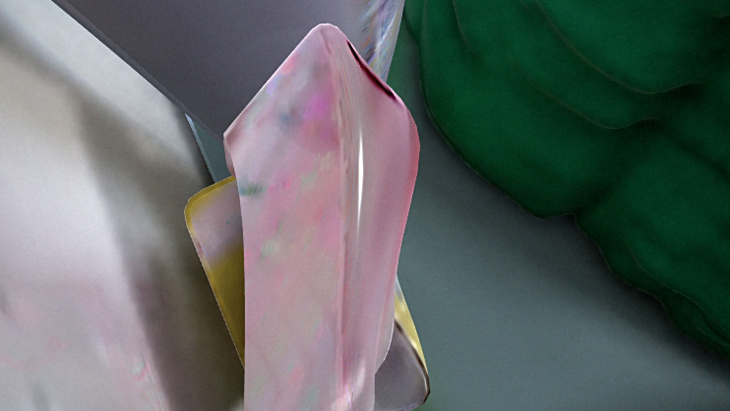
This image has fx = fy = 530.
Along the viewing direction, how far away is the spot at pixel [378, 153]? about 10 centimeters
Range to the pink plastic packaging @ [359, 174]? about 10 centimeters
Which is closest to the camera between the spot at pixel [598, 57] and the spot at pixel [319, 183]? the spot at pixel [319, 183]
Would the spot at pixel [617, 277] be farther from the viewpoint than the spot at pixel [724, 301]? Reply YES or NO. YES
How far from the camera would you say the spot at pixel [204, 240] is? about 15 centimeters
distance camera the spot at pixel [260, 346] about 11 centimeters
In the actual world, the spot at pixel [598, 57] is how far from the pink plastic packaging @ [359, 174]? about 12 centimeters
